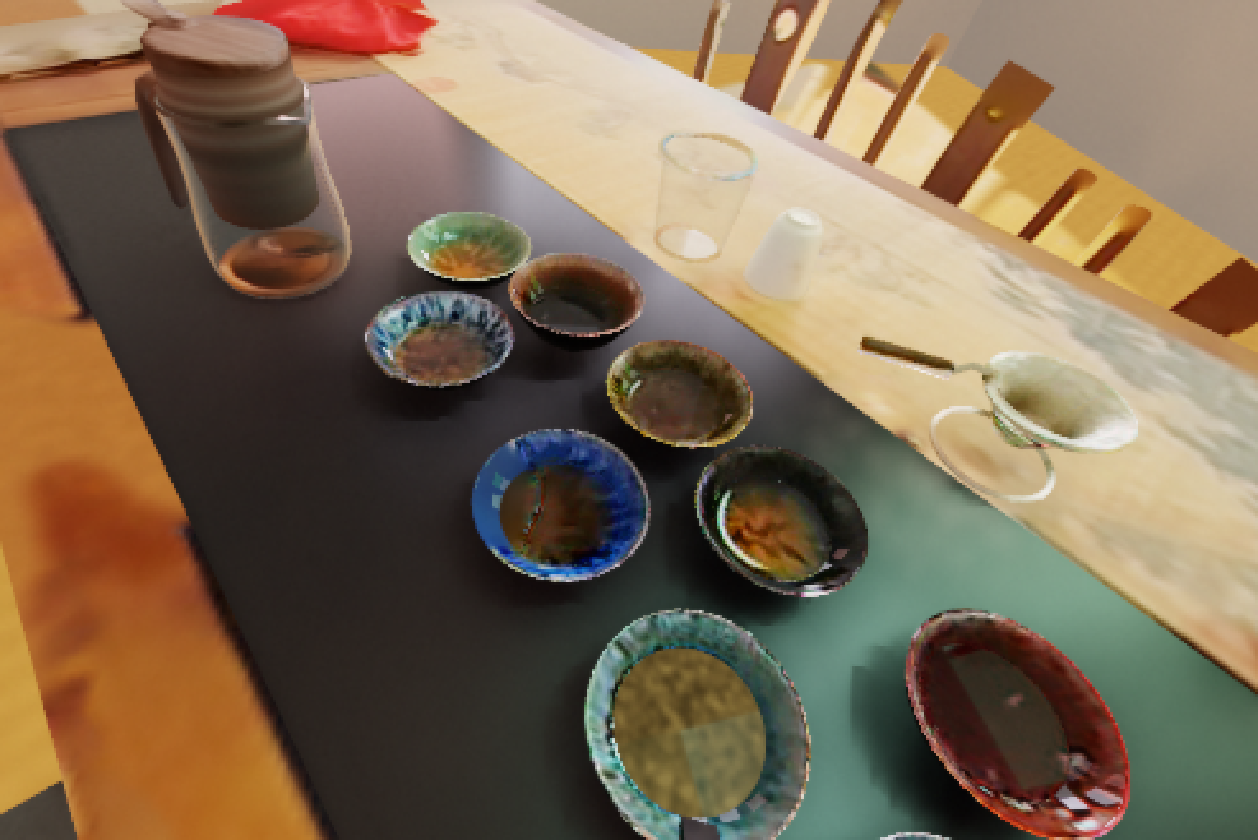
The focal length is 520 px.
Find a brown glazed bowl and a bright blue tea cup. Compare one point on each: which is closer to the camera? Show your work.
Brown glazed bowl: at (598, 302), depth ≈ 34.9 cm
Bright blue tea cup: at (555, 509), depth ≈ 25.7 cm
Compare the depths: 25.7 < 34.9
Answer: bright blue tea cup
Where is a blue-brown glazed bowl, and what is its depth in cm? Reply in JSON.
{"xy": [445, 322], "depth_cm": 33.0}
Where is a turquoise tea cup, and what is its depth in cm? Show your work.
Location: (672, 744)
Edge pixels: (586, 735), (808, 735)
Apparent size = 808 - 586 = 222 px
True size ≈ 8.4 cm
Depth = focal length × true size / apparent size = 520 × 8.4 / 222 = 19.7 cm
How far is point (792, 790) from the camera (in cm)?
18.5
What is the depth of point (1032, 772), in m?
0.21
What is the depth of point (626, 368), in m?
0.31
